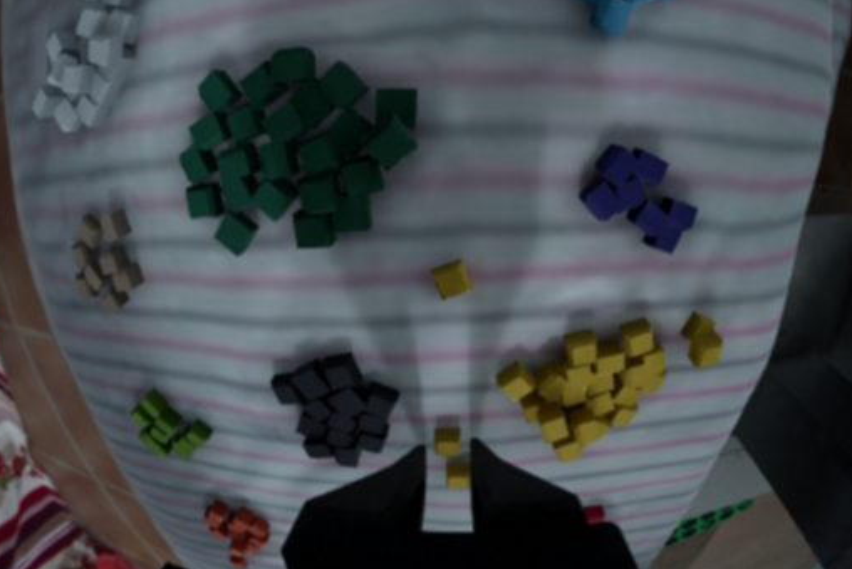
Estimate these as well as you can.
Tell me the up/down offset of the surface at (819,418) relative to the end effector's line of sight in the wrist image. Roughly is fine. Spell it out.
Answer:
Down by twelve centimetres.
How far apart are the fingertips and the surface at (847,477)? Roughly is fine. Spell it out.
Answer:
Forty centimetres.
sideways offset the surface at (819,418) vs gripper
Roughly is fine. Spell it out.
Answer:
Right by thirty-eight centimetres.
